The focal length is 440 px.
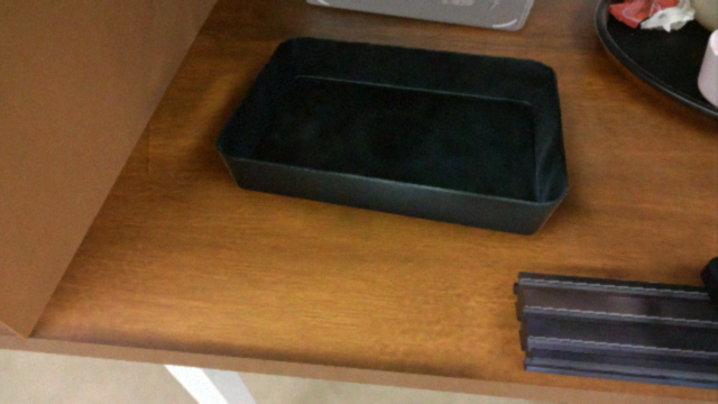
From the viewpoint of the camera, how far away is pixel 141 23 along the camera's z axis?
1.397ft

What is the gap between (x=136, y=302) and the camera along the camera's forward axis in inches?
12.11

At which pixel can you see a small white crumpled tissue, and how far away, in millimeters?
[677, 16], 512 millimeters

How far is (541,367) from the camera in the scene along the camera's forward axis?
265 millimetres

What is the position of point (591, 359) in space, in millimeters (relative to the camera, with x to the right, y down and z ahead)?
(134, 91, 254)

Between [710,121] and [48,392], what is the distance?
127.9 cm

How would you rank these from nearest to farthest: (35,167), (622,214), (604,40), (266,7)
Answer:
(35,167) < (622,214) < (604,40) < (266,7)

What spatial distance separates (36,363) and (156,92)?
939 millimetres

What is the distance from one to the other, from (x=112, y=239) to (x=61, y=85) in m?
0.118

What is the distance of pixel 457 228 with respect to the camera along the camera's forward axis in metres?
0.344

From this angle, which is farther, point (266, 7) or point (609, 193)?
point (266, 7)

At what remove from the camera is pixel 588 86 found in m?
0.463

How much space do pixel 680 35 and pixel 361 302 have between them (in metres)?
0.506

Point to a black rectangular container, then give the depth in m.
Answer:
(349,149), 0.401 m

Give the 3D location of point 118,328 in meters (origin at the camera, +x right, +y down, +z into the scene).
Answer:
(-0.161, 0.084, 0.295)

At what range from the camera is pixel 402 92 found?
0.457 m

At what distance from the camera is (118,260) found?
33.1 cm

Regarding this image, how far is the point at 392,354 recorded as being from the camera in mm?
280

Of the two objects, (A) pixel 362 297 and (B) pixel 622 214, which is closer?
(A) pixel 362 297
